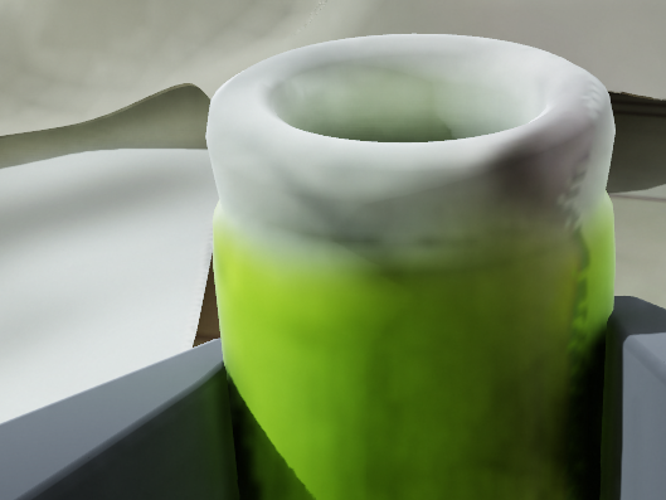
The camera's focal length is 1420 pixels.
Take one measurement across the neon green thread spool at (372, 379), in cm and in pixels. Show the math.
Physical size: about 1.9 cm
Opposite edges: (227, 379), (604, 379)
Apparent size = 604 - 227 = 377 px
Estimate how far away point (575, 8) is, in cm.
26.9
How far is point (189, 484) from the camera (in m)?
0.067
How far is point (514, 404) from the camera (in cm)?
6.9
